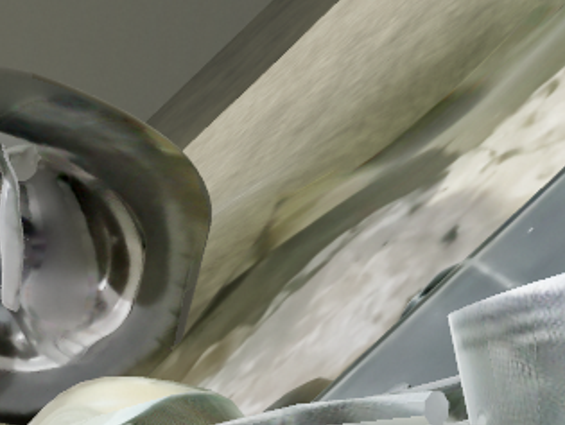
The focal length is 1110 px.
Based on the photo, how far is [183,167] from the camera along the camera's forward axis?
4.300 feet

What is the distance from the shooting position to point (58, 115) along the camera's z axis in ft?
3.95

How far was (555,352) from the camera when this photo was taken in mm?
235

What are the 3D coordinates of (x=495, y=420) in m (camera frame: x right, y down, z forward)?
(0.048, 0.047, 0.244)

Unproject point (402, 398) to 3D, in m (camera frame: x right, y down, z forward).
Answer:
(0.023, 0.036, 0.212)

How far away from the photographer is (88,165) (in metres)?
1.25

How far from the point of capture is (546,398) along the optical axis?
0.770ft

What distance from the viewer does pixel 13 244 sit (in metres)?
1.17

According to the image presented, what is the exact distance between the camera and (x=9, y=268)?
46.33 inches

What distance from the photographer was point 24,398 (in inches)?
52.69

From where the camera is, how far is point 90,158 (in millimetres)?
1239
